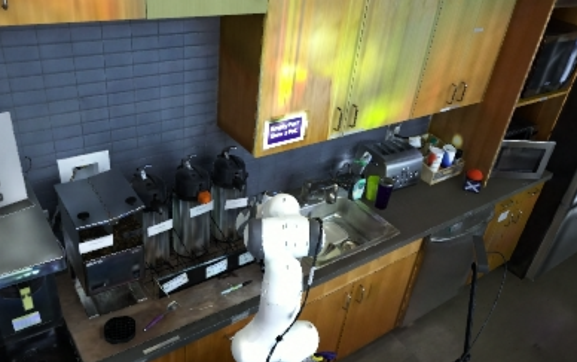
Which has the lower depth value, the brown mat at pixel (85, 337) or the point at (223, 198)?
the brown mat at pixel (85, 337)

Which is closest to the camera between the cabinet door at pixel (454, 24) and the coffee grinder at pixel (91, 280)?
the coffee grinder

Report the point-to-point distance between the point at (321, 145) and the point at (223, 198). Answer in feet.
2.5 feet

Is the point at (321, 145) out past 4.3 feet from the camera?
yep

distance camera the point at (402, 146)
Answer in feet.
9.0 feet

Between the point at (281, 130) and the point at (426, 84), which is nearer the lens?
the point at (281, 130)

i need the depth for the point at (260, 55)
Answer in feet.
5.7 feet

